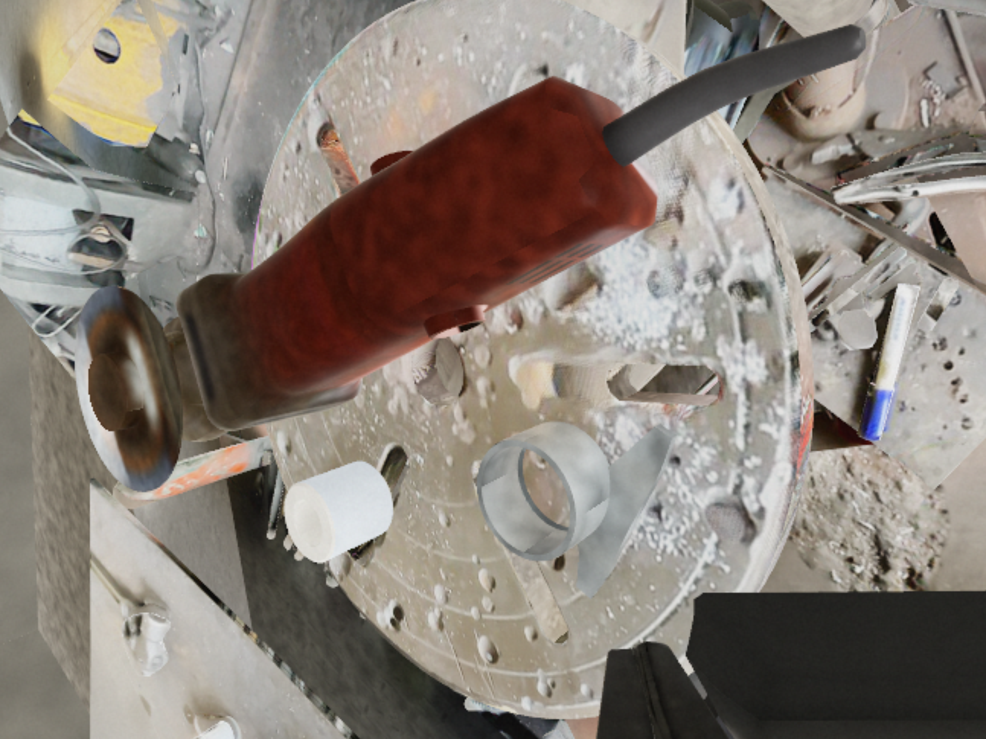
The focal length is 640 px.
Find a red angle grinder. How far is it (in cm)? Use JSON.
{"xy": [590, 195], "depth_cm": 15.3}
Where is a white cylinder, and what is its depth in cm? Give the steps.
Pixel: (354, 508)
Opposite edges: (289, 533), (387, 484)
Size in the image = sqrt((387 - 289)^2 + (533 - 484)^2) = 110 px
Physical size: about 4.5 cm
Distance = focal length * physical size / size in the image = 640 * 4.5 / 110 = 26.2 cm
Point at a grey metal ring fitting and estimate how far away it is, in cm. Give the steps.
Pixel: (590, 486)
Opposite edges: (495, 443), (638, 517)
Size in the image = sqrt((638 - 495)^2 + (517 - 443)^2) = 161 px
Physical size: about 5.0 cm
Distance = focal length * physical size / size in the image = 640 * 5.0 / 161 = 19.9 cm
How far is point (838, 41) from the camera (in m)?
0.128
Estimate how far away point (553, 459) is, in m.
0.190
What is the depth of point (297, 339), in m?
0.211
